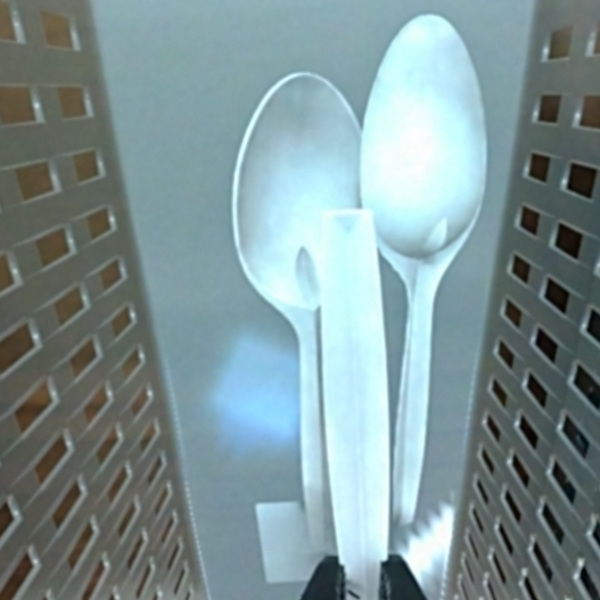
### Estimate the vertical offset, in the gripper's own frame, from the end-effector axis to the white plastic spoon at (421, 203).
74mm up

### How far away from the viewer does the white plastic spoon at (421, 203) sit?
112mm

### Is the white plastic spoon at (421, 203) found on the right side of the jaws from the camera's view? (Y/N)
Y

